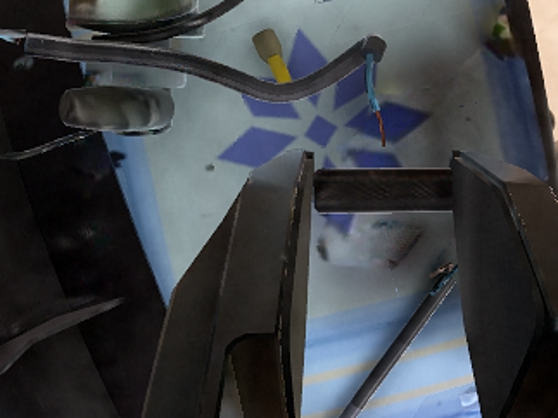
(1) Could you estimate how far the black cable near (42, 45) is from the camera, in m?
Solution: 0.151 m
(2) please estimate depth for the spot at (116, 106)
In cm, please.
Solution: 17.2 cm
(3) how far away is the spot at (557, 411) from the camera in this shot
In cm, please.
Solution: 6.1 cm
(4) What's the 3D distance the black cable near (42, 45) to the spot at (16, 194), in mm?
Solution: 109 mm
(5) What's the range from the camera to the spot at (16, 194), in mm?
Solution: 240 mm
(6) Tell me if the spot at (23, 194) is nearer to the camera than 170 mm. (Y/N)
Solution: N
